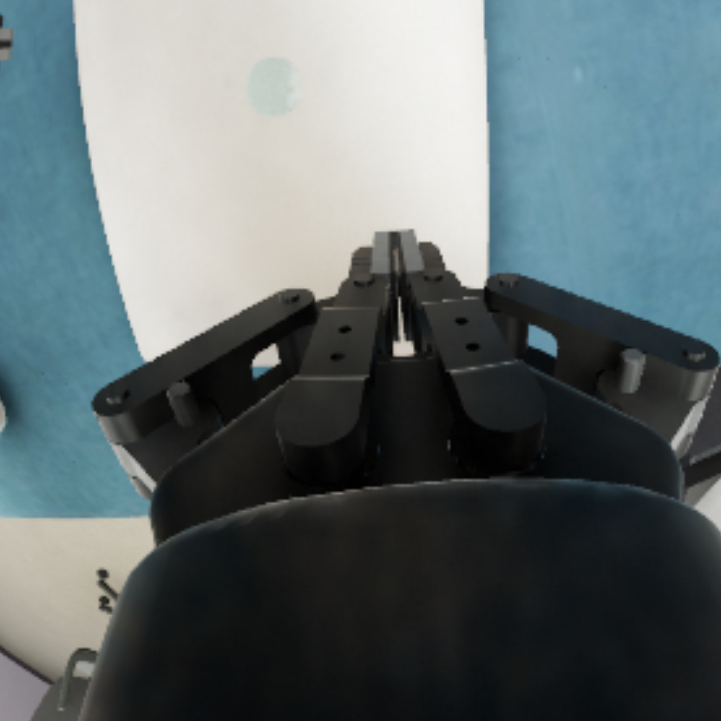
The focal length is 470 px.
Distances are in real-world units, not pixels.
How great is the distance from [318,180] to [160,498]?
18.1cm

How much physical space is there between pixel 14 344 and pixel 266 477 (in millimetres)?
342

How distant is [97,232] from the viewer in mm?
246

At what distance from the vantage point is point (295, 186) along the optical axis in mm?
214

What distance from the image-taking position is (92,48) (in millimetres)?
178

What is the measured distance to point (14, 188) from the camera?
0.232 meters

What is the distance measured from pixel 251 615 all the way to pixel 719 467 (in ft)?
1.472

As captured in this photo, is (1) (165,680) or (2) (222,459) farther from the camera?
(2) (222,459)

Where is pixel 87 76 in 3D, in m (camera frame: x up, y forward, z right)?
(0.138, 0.187, -0.150)

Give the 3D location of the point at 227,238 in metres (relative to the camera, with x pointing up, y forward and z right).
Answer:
(0.061, 0.231, -0.069)

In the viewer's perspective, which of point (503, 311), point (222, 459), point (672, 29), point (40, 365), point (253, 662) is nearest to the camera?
point (253, 662)

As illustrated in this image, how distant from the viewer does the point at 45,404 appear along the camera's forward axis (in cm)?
32.9

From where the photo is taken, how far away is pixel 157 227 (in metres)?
0.231

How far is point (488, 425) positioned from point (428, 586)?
0.038 metres

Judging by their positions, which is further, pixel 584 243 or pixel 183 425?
pixel 584 243

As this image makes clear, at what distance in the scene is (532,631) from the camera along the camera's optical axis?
2.2 centimetres

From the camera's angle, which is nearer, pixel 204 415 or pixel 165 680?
pixel 165 680

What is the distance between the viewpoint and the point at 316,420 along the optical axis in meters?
0.066

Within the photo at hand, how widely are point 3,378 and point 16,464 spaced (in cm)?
11.6

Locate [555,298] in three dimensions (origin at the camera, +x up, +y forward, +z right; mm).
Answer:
(13, 100, 44)

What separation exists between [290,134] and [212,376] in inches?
5.93

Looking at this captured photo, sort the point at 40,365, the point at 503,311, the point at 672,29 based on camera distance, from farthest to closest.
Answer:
the point at 40,365 → the point at 672,29 → the point at 503,311

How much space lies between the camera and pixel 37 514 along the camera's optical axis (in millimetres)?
426
